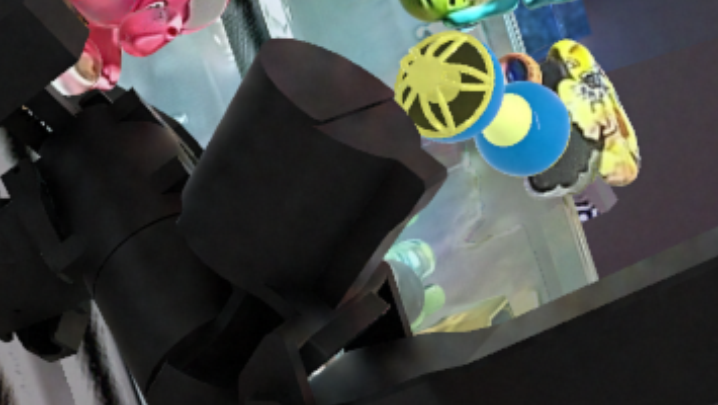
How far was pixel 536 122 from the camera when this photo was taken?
2.025ft

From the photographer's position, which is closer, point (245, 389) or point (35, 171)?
point (245, 389)

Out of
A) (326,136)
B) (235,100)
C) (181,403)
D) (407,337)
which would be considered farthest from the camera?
(407,337)

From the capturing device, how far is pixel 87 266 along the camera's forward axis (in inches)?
13.20

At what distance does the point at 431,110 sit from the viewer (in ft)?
1.83

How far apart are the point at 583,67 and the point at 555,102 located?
8.7 cm

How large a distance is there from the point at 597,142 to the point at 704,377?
1.570 feet

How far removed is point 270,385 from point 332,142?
7.3cm

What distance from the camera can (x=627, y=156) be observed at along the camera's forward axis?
70.4cm

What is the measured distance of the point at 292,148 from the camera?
0.27 m

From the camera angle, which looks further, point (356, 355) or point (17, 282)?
point (17, 282)

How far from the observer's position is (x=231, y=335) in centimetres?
30.5

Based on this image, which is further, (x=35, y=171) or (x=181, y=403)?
(x=35, y=171)

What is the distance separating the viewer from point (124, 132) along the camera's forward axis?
0.35 meters

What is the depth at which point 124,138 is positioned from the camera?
35.3 centimetres

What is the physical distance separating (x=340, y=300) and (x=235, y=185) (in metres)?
0.05

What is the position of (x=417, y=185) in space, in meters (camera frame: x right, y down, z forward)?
(0.017, -0.005, 0.276)

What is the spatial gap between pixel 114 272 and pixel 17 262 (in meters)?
0.05

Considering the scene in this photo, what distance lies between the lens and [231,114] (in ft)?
0.93

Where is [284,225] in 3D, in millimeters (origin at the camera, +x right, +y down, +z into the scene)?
(-22, 7, 279)

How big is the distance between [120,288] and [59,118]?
7.6 cm

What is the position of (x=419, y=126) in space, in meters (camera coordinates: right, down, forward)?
(0.035, -0.044, 0.555)

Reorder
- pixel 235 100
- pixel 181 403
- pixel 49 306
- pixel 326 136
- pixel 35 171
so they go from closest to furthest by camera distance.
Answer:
pixel 326 136 → pixel 235 100 → pixel 181 403 → pixel 35 171 → pixel 49 306
